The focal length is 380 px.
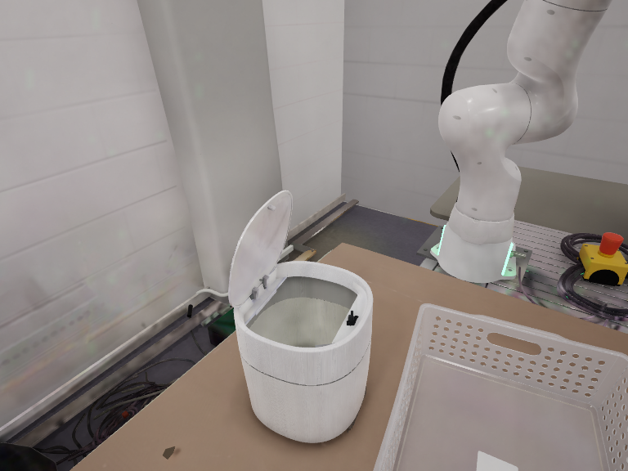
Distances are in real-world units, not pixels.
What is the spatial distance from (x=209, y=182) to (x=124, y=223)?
0.375 meters

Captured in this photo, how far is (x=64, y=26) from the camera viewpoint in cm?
117.1

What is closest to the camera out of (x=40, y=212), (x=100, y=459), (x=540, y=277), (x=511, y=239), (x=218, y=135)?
(x=100, y=459)

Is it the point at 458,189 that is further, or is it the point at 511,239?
the point at 458,189

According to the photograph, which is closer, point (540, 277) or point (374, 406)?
point (374, 406)

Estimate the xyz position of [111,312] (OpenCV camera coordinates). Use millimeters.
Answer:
(-842, 322, 1580)

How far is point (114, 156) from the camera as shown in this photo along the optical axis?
141.1 cm

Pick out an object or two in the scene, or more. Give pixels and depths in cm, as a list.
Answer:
- white plastic basket [463, 429]: 40.3 cm
- white trash bin [293, 352]: 32.6 cm

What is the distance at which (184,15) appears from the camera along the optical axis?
4.350 feet

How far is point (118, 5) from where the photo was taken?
50.50 inches

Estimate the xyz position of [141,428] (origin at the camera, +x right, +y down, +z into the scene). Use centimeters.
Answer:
(-18.7, 21.0, 41.3)

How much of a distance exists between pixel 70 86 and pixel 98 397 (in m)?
1.125

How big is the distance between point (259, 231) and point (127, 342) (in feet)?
5.146

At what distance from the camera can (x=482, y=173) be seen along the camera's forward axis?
0.701m

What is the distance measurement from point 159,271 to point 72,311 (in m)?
0.378

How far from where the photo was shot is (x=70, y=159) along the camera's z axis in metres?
1.289

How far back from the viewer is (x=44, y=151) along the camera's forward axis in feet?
3.995

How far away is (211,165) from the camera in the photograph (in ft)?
5.292
